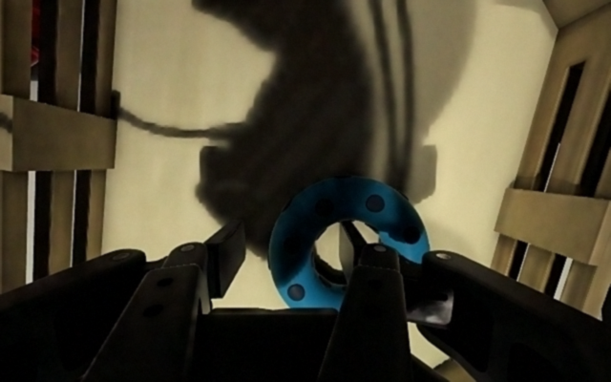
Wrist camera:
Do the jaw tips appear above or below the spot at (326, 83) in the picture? Below
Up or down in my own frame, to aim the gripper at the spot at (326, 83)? Up
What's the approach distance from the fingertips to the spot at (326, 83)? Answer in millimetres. 25 millimetres
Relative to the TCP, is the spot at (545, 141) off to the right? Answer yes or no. Yes
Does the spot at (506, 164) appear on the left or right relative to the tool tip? Right
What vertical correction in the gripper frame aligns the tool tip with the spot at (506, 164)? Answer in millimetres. Up: 39 millimetres
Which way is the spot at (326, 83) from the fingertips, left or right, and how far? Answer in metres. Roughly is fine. Right: 0.02 metres
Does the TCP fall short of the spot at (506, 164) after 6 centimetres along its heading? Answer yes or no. No
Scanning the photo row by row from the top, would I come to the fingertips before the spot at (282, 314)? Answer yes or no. Yes
